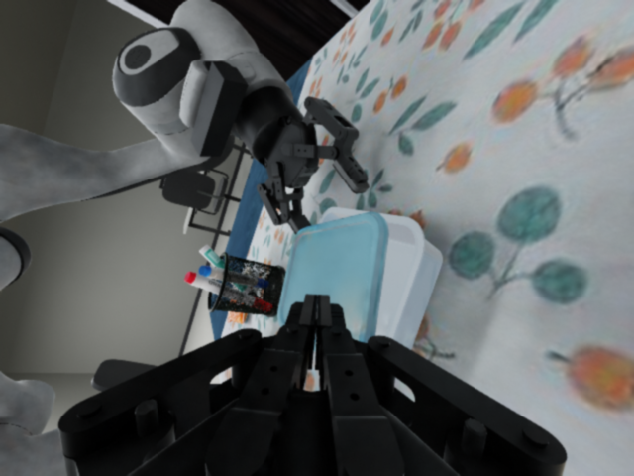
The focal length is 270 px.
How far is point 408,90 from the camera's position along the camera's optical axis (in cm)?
27.9

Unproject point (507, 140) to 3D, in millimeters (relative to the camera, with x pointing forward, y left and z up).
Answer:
(177, -126, 64)

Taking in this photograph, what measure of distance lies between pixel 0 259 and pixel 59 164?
0.606 feet

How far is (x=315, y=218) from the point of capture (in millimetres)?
389

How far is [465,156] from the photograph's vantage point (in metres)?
0.202

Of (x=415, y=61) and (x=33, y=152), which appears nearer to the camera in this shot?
(x=415, y=61)

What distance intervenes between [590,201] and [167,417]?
0.200 m

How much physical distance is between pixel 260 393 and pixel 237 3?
4.085 feet

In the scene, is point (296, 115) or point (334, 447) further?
point (296, 115)

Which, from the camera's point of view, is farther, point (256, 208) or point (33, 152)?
point (256, 208)

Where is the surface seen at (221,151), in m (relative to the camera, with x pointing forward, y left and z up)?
(0.305, 0.109, 0.099)

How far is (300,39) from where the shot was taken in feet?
3.407

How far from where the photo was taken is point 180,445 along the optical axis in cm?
6.2

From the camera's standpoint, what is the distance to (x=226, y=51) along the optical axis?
0.992ft

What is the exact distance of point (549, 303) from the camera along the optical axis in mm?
138

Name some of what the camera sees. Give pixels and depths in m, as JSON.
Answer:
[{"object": "white marker", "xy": [194, 279], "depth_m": 0.339}, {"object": "black mesh pen cup", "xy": [231, 306], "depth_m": 0.383}]

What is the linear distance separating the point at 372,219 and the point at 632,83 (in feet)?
0.477

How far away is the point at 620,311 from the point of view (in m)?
0.116
